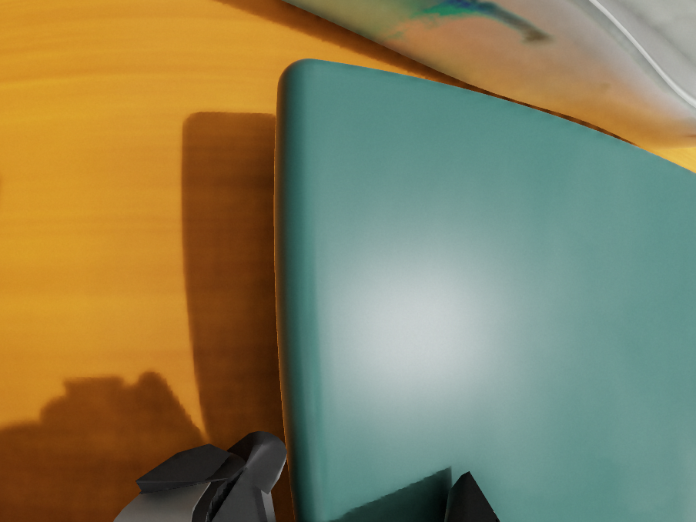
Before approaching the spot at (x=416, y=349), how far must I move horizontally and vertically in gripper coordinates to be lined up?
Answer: right 1.2cm, then up 4.1cm
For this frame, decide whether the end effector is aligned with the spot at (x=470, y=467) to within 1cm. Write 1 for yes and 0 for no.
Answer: 0
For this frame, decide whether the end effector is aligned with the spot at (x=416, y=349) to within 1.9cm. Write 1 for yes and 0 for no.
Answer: 0
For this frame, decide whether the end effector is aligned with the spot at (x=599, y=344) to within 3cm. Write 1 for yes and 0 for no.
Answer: 0
